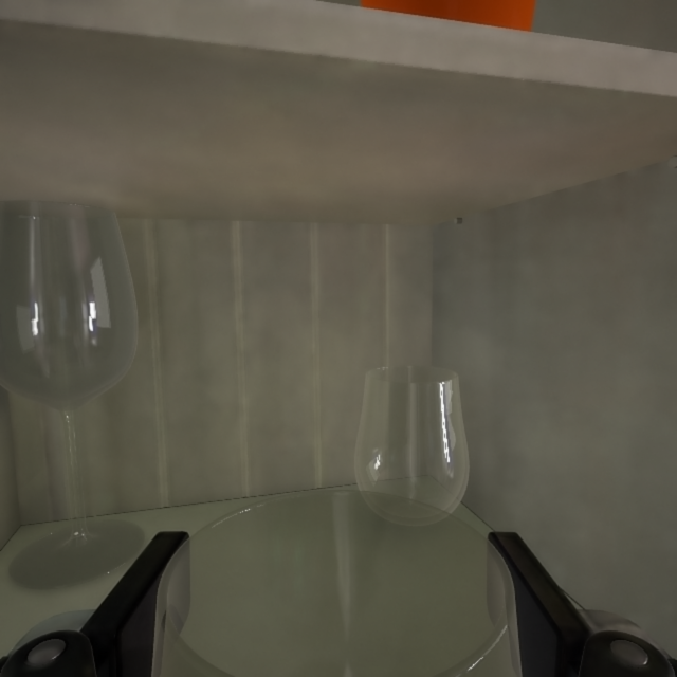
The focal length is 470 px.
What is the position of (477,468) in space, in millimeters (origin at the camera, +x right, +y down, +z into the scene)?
(109, 102, 366)

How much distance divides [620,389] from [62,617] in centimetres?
24.3

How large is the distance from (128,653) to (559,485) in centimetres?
26.0

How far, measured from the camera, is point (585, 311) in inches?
9.95

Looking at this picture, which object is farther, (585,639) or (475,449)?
(475,449)

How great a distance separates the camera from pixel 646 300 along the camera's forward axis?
0.711 feet

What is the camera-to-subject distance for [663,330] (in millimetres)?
209

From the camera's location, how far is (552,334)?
0.278m

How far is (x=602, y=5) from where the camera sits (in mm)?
233

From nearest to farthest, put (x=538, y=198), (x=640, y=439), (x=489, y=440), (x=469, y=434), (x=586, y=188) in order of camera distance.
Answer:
(x=640, y=439), (x=586, y=188), (x=538, y=198), (x=489, y=440), (x=469, y=434)

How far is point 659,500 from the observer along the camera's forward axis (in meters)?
0.214

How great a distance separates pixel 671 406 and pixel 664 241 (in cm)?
7.3

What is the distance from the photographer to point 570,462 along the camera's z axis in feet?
0.880

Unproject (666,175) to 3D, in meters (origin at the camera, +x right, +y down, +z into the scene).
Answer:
(0.144, -0.072, 0.204)

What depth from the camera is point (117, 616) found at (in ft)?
0.271

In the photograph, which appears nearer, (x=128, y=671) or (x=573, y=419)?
(x=128, y=671)
